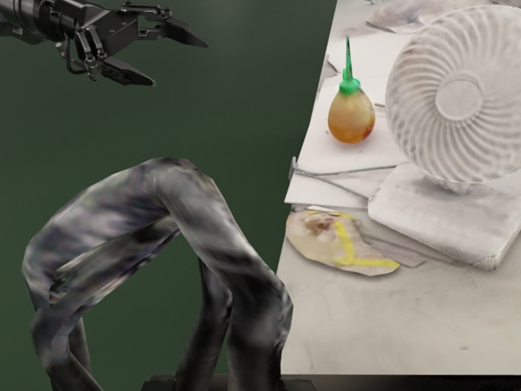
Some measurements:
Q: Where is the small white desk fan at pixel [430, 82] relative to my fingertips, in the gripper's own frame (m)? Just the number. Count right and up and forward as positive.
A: [0.205, 0.204, 0.251]
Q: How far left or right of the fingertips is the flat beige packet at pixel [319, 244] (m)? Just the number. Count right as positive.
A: 0.115
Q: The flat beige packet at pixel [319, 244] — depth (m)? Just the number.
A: 0.546
